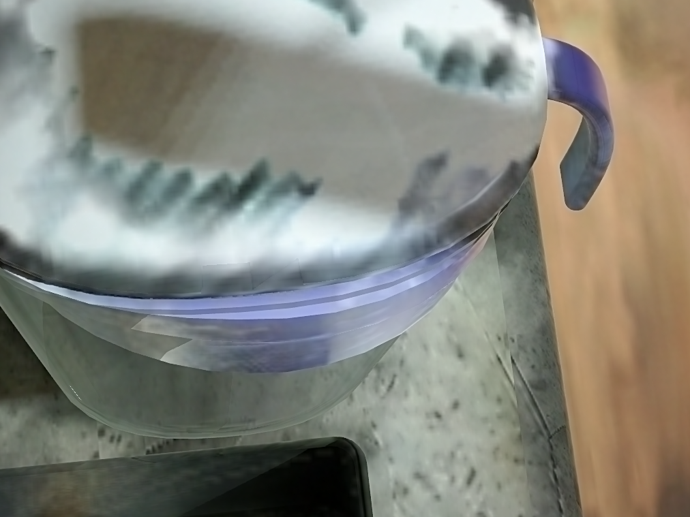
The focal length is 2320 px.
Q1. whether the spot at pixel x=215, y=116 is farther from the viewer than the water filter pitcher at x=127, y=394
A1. Nope.

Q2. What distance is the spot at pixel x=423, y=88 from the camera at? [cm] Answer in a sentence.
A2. In camera coordinates, the spot at pixel x=423, y=88 has a depth of 77.1 cm.

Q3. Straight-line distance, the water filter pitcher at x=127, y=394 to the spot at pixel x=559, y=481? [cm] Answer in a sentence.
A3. The real-world distance between the water filter pitcher at x=127, y=394 and the spot at pixel x=559, y=481 is approximately 20.7 cm.

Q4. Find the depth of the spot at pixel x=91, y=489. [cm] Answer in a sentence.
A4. The picture puts the spot at pixel x=91, y=489 at a depth of 105.8 cm.

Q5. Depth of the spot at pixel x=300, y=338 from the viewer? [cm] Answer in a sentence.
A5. The depth of the spot at pixel x=300, y=338 is 78.8 cm.

